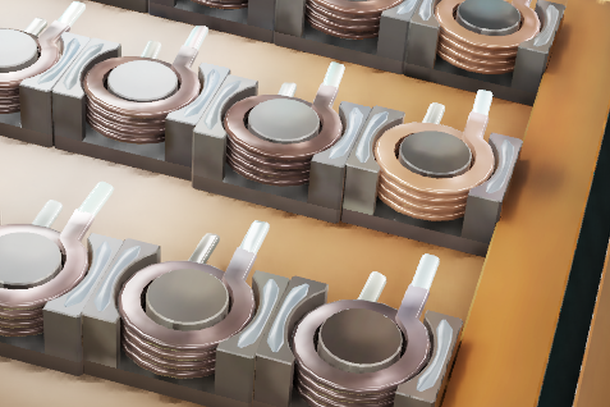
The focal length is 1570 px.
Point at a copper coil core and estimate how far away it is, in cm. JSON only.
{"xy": [437, 196], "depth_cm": 31.8}
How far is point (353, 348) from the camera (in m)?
0.278
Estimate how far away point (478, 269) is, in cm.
32.1
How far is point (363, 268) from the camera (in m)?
0.319
